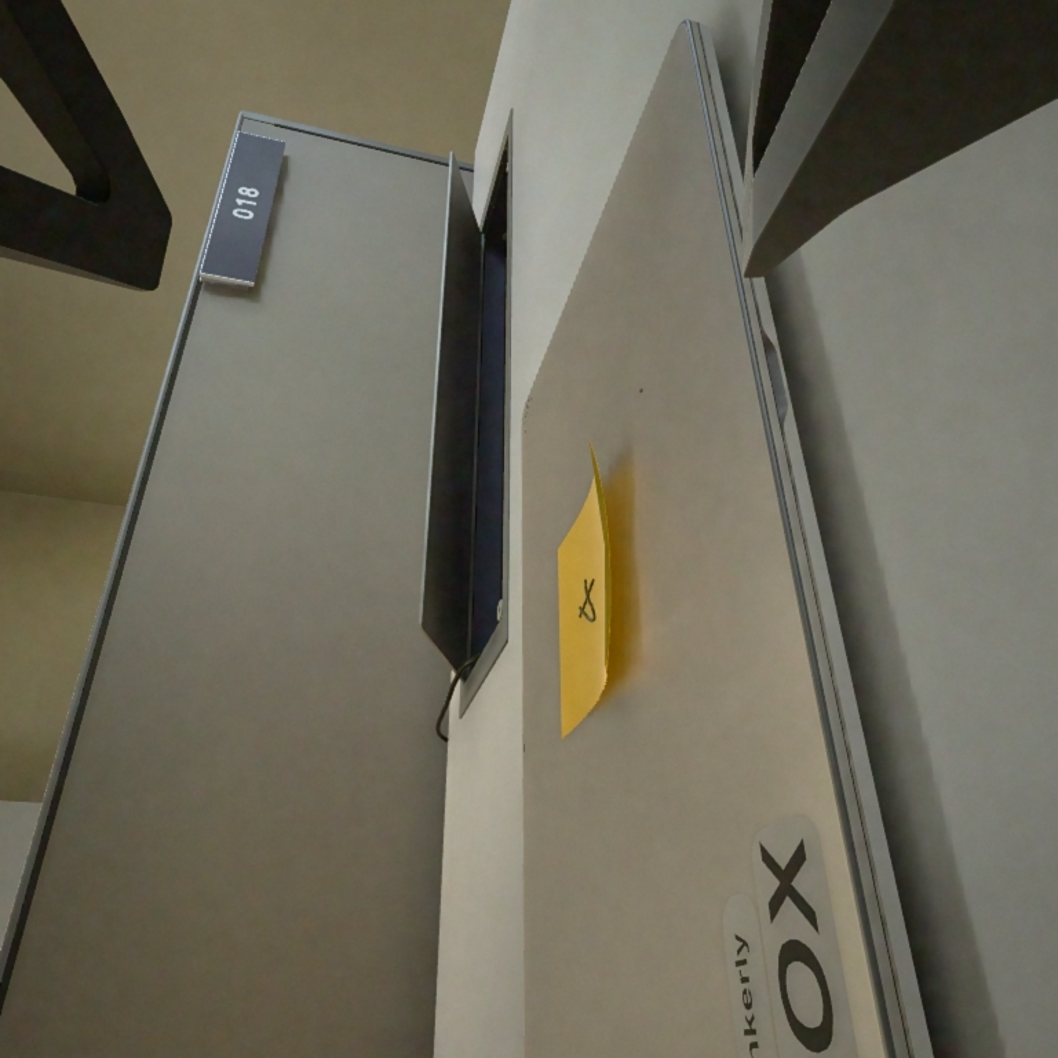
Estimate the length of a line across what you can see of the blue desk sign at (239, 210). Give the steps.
Actual size: about 5.0 cm
Edges: (217, 206), (268, 217)
Apparent size = sqrt((268 - 217)^2 + (217 - 206)^2) = 52 px
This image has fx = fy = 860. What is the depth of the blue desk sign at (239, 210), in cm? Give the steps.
Depth = focal length * actual size / apparent size = 860 * 5.0 / 52 = 82.7 cm
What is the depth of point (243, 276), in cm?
83.9
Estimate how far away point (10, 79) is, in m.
0.115
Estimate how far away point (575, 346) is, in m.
0.363
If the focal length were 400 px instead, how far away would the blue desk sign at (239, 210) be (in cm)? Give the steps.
Depth = focal length * actual size / apparent size = 400 * 5.0 / 52 = 38.5 cm
